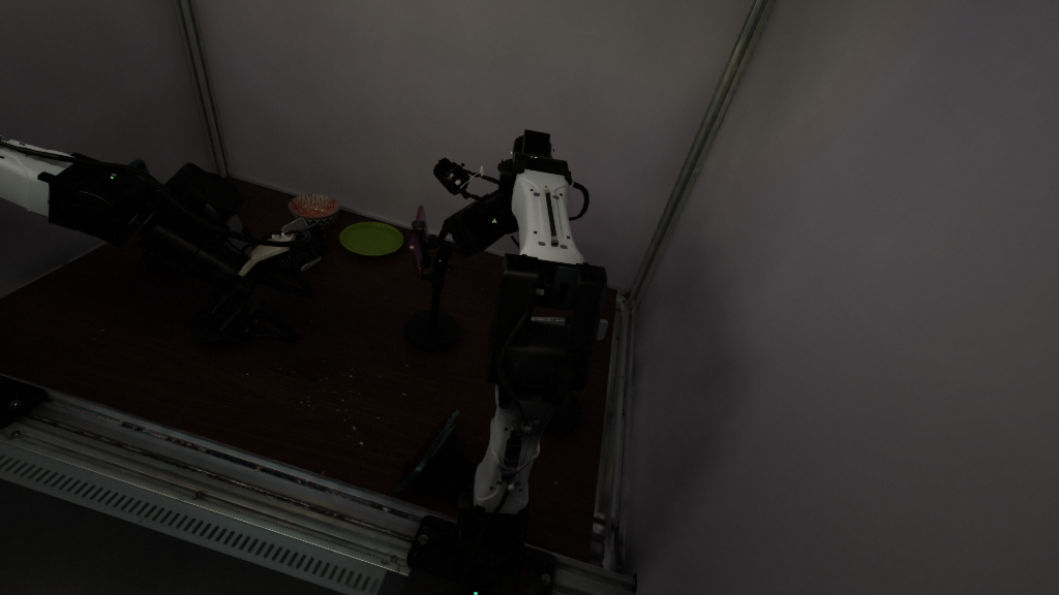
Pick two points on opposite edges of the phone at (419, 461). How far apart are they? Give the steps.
Physical size ≈ 15.0 cm
Edges: (398, 492), (456, 409)
Size in pixels = sqrt((456 - 398)^2 + (492 - 409)^2) = 101 px
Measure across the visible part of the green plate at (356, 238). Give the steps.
Physical size ≈ 15.1 cm
Edges: (339, 239), (403, 239)
Size in pixels = 403 - 339 = 64 px
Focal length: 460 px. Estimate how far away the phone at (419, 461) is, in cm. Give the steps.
Depth = focal length * physical size / size in pixels = 460 * 15.0 / 101 = 68.3 cm
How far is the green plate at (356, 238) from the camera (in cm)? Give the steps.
Depth = focal length * physical size / size in pixels = 460 * 15.1 / 64 = 108.5 cm
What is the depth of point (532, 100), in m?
1.037
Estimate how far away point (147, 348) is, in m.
0.806
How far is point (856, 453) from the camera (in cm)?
31.8
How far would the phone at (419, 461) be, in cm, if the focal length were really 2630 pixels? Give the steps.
Depth = focal length * physical size / size in pixels = 2630 * 15.0 / 101 = 390.6 cm
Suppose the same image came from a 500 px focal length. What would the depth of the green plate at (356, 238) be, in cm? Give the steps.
Depth = focal length * physical size / size in pixels = 500 * 15.1 / 64 = 118.0 cm
